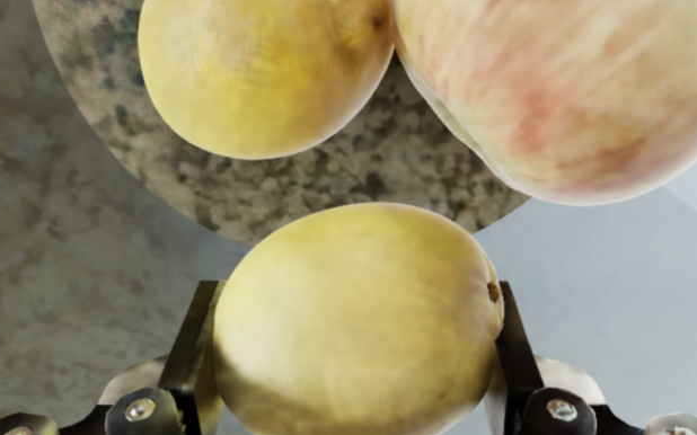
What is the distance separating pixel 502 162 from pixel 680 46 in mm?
39

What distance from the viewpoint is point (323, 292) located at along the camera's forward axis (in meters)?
0.109

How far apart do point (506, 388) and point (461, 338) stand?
0.012 m

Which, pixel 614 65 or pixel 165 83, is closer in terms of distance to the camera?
pixel 614 65

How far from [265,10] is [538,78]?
5.8 cm

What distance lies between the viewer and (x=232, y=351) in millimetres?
116

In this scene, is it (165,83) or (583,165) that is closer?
(583,165)

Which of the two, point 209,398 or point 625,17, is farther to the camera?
point 209,398

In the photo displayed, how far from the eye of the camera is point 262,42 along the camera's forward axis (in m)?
0.119

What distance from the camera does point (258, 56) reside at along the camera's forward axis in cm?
12.0

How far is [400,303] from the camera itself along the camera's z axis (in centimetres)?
10.7

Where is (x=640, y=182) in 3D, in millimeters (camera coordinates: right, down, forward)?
(60, -7, 114)

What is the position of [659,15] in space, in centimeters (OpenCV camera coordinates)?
(5.2, -3.4, 9.2)

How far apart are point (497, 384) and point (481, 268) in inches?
0.95

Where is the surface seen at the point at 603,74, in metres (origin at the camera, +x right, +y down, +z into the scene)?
(0.044, -0.025, 0.096)

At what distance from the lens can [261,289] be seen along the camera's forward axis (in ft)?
0.376

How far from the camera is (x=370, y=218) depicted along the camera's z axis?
11.9cm

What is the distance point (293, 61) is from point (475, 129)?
0.042m

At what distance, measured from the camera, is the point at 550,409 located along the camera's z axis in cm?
9.9

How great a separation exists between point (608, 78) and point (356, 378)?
0.070m

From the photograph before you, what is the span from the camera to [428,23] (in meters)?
0.112
